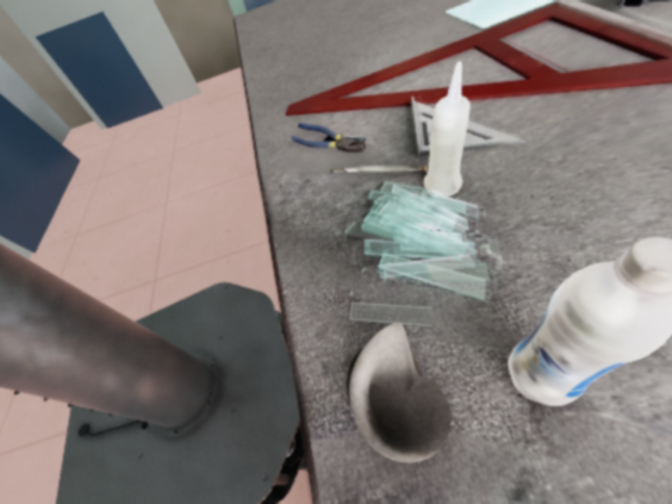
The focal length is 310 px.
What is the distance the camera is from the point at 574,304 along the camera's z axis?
20.4 cm

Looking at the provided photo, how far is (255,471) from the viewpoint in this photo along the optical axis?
0.63 meters

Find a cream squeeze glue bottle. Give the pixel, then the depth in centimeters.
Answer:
(455, 130), 41.6 centimeters

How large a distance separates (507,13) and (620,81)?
1.414ft

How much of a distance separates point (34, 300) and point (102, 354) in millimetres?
135

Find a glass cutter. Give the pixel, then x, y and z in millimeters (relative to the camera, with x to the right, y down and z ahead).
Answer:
[396,168], at (107, -150, 558)

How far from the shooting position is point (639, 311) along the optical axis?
17.9 cm

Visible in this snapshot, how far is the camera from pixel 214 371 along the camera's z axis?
76.0 centimetres

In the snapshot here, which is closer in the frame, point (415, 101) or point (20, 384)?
point (20, 384)

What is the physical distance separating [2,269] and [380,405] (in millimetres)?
478

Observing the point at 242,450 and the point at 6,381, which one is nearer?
the point at 6,381

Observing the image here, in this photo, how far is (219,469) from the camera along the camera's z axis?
64.1cm

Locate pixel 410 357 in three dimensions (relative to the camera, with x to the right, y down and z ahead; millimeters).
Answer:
(83, 119, 351)

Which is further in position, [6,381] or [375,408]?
[6,381]

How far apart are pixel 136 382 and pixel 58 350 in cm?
15.9

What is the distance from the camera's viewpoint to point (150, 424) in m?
0.71

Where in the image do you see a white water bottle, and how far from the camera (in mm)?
[598, 304], 191 mm

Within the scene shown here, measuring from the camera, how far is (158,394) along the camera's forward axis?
592mm

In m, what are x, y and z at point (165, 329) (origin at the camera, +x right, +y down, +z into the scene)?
(-0.497, 0.225, 0.879)

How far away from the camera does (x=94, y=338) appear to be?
465 millimetres
